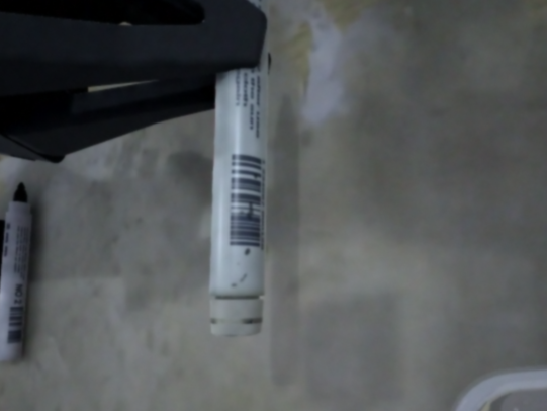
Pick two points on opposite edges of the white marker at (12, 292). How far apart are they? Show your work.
Real size ≈ 12.2 cm
Edges: (7, 360), (22, 182)
Size in the image = sqrt((22 - 7)^2 + (360 - 182)^2) = 179 px
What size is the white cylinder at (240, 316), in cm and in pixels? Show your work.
Real size ≈ 1.3 cm
Edges: (210, 316), (262, 316)
Size in the image = 262 - 210 = 52 px
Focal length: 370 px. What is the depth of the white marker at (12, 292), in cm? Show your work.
Distance from the camera = focal length * real size / size in the image = 370 * 12.2 / 179 = 25.2 cm
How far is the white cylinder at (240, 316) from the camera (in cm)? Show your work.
Distance from the camera = focal length * real size / size in the image = 370 * 1.3 / 52 = 9.2 cm
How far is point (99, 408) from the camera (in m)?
0.23
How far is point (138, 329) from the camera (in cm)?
22.4
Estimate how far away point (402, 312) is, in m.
0.17
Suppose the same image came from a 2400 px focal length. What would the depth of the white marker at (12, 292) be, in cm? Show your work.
Distance from the camera = focal length * real size / size in the image = 2400 * 12.2 / 179 = 163.6 cm
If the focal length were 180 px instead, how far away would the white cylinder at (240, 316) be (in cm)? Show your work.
Distance from the camera = focal length * real size / size in the image = 180 * 1.3 / 52 = 4.5 cm
